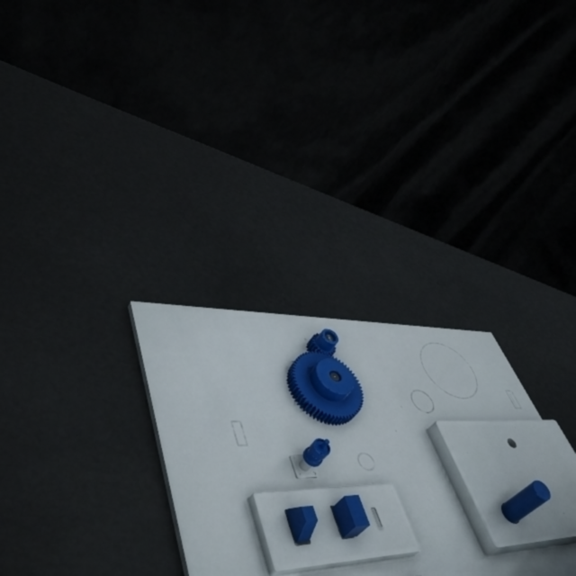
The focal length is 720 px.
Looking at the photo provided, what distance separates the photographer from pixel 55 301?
1.644 ft

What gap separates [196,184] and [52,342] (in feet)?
0.814

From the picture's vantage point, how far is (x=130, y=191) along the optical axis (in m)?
0.622

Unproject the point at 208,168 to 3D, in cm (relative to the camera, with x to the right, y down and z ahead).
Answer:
(-7.8, -11.7, 70.2)

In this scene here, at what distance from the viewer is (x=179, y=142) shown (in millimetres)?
709

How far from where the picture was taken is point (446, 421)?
58.1 centimetres

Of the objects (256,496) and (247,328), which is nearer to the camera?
(256,496)

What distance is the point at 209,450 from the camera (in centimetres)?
47.0

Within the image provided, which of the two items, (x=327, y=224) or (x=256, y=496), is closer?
(x=256, y=496)

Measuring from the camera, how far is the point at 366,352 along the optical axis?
0.615m

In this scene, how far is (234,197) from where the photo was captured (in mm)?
690

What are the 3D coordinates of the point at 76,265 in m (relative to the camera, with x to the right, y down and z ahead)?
(-0.157, -0.016, 0.533)

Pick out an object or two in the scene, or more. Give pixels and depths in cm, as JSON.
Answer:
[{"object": "small blue block", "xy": [297, 520], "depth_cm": 44.4}, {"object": "blue cylinder", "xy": [518, 507], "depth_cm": 52.8}, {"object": "small blue toothed ring", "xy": [325, 346], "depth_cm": 57.1}, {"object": "large blue gear", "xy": [346, 401], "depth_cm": 54.7}]

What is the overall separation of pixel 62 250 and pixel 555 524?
43.3 cm

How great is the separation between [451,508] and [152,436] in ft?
0.764

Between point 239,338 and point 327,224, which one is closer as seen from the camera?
point 239,338

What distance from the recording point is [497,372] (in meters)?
0.688

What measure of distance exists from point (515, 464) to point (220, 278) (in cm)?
28.6
